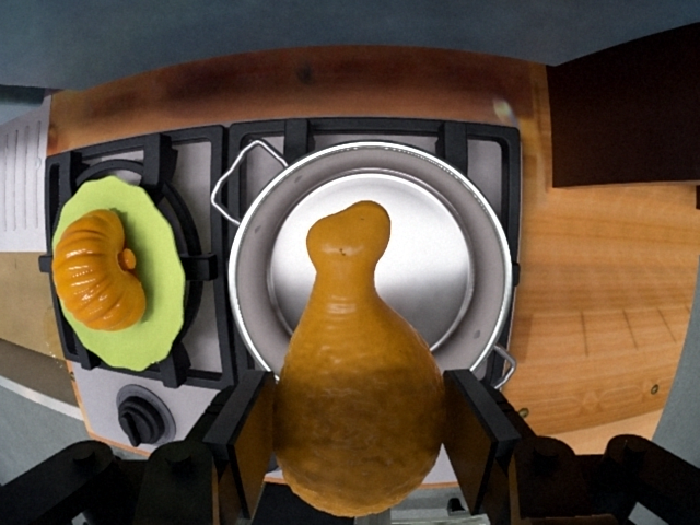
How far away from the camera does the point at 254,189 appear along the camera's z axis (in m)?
0.173

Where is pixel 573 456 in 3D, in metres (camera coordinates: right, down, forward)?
(0.039, 0.034, 0.045)

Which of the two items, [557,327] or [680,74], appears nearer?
[680,74]

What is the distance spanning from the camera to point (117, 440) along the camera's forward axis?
20.8 centimetres

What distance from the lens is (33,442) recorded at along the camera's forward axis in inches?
38.53

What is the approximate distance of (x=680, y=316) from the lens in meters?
0.183

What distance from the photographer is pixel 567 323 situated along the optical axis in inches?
7.41

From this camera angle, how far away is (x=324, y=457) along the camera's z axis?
6.7 cm

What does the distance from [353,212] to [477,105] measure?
0.146 metres

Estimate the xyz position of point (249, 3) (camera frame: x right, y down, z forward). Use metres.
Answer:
(-0.030, -0.077, 0.079)

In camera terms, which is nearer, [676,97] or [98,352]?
[676,97]

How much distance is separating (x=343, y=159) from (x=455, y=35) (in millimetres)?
66

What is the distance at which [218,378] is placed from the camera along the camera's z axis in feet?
0.593

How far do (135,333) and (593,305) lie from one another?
0.912ft

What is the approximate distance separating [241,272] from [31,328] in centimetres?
45.4

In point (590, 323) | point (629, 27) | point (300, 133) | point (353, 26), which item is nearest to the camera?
point (629, 27)

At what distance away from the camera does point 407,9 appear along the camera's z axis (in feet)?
0.283
